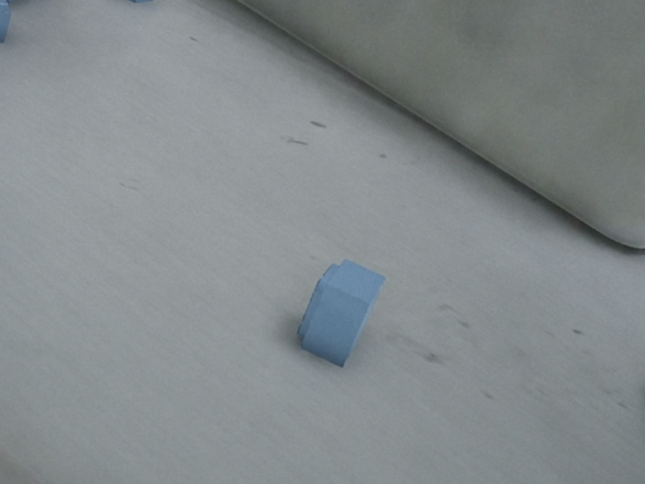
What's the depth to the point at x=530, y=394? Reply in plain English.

Its depth is about 242 mm.

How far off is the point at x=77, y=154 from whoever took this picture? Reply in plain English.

The point at x=77, y=154 sits about 271 mm away.

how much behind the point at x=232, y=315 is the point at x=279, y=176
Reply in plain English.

by 84 mm

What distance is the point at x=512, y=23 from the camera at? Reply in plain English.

Looks like 383 mm.

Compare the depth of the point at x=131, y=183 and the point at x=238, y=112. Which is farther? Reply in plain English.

It would be the point at x=238, y=112.

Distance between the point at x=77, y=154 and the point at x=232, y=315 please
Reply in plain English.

About 73 mm apart.

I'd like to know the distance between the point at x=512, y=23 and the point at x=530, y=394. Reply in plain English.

About 181 mm, straight-line.

